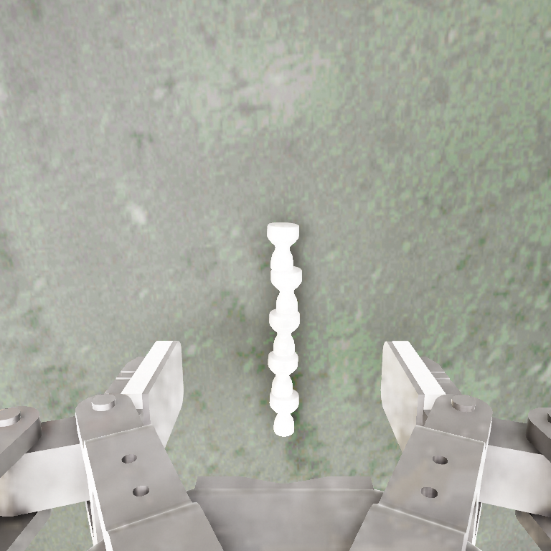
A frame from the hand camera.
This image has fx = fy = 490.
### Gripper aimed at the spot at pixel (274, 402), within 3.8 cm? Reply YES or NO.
YES

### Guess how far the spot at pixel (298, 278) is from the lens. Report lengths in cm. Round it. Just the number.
17

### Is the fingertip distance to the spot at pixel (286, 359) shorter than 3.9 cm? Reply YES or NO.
YES

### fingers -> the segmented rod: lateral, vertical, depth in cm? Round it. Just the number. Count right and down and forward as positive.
[+0, -1, +2]

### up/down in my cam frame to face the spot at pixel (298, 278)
up

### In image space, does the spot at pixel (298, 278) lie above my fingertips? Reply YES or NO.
YES

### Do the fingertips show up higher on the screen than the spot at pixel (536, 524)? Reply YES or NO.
YES

